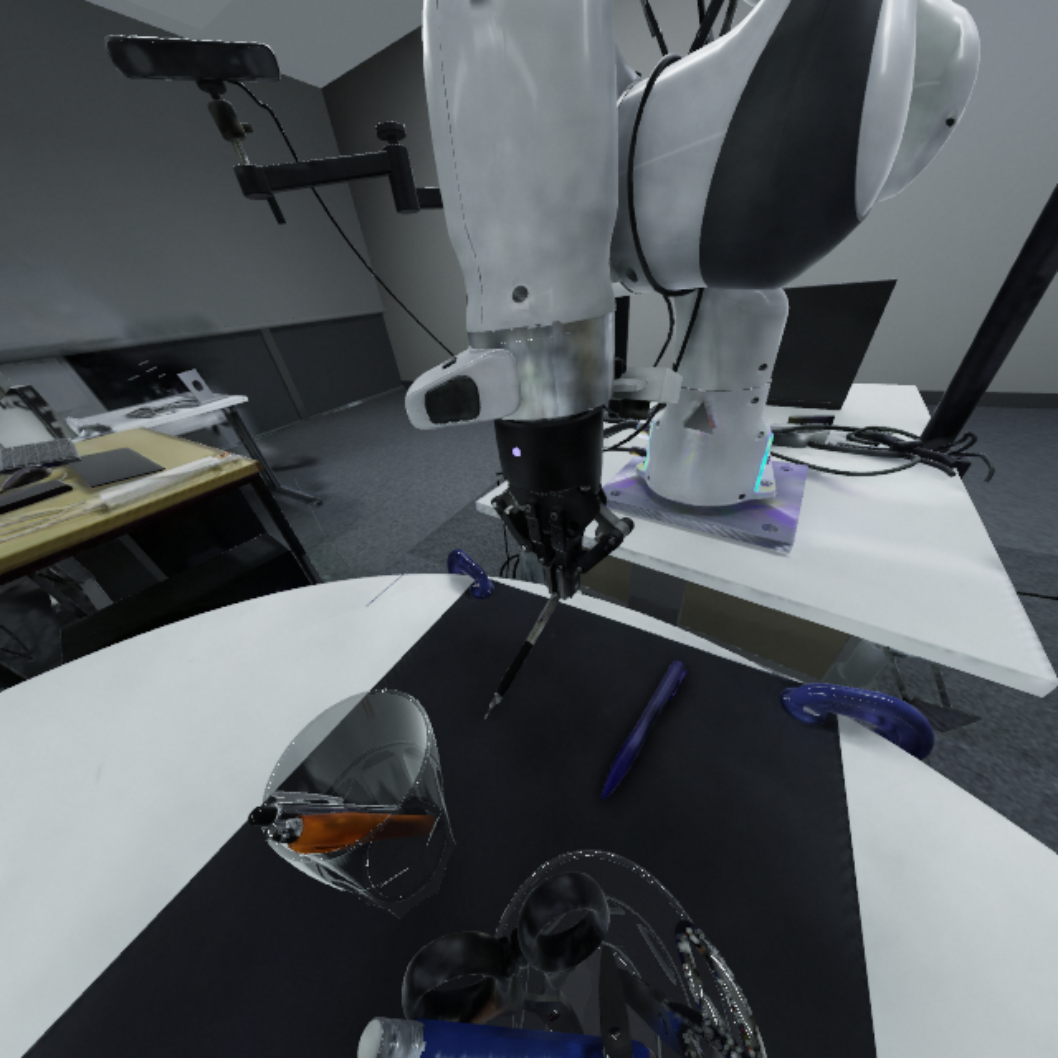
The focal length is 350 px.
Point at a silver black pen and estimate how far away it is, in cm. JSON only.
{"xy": [508, 678], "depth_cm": 28.8}
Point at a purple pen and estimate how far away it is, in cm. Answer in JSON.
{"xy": [627, 759], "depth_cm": 25.7}
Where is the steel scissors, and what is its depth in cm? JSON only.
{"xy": [652, 1009], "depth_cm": 13.2}
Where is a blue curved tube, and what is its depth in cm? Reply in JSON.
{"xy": [875, 708], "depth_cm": 25.7}
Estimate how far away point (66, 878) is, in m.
0.246
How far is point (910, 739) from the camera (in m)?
0.266
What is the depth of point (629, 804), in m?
0.244
